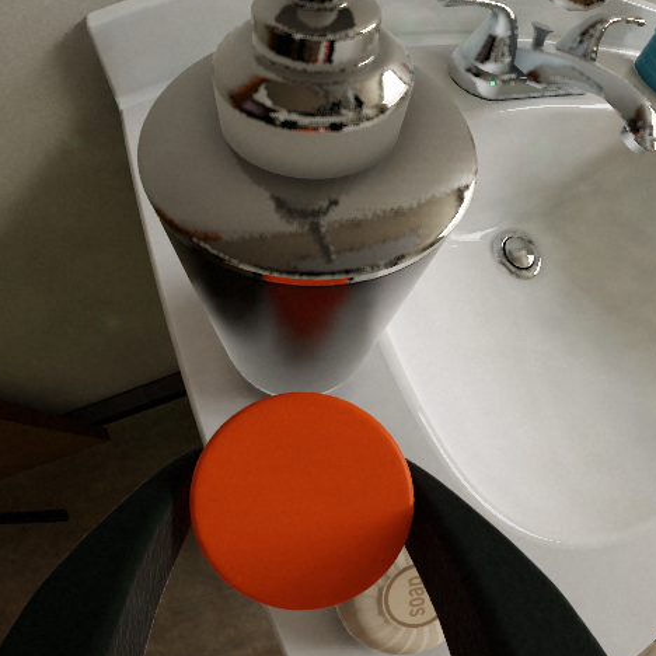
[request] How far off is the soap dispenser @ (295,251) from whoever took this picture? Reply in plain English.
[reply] The camera is separated from the soap dispenser @ (295,251) by 0.065 m.
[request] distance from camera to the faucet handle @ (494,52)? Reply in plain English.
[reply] In this image, the depth of the faucet handle @ (494,52) is roughly 0.235 m.
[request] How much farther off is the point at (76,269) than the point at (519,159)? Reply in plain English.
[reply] Measured from the camera, the point at (76,269) sits behind the point at (519,159) by 0.080 m.
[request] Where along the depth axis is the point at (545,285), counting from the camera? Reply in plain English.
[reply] The camera sees the point at (545,285) at a depth of 0.379 m.
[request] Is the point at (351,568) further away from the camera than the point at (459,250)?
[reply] No.
